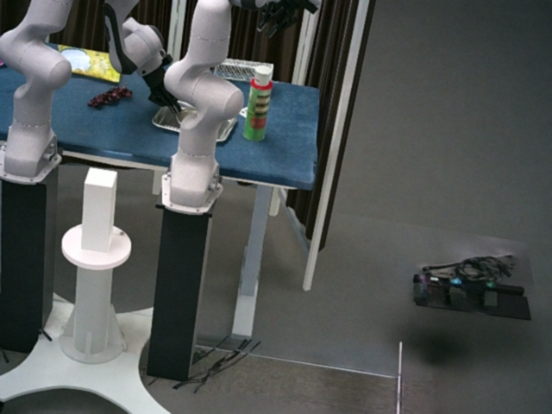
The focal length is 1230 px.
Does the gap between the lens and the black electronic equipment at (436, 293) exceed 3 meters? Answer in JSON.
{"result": true}
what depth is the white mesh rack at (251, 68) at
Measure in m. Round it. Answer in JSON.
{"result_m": 4.2}
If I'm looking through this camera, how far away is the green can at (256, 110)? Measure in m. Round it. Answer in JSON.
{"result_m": 3.9}
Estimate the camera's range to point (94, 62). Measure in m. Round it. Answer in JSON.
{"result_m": 4.2}
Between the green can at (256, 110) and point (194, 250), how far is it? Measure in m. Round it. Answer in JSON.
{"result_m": 0.5}
